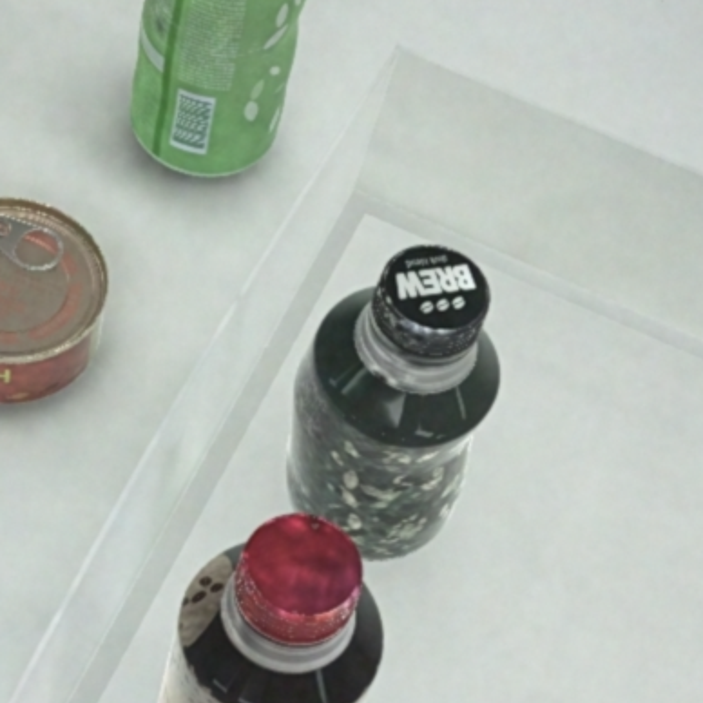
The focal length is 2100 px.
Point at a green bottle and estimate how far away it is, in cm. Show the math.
Position in the image: (240, 48)
Edges: (135, 67), (286, 86)
Span in the image = sqrt((286 - 135)^2 + (86 - 67)^2) = 152 px
Physical span ≈ 6.1 cm
Depth = focal length * physical span / span in the image = 2100 * 6.1 / 152 = 84.3 cm
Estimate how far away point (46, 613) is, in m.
0.754
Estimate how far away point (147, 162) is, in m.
0.868
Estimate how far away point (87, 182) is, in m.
0.859
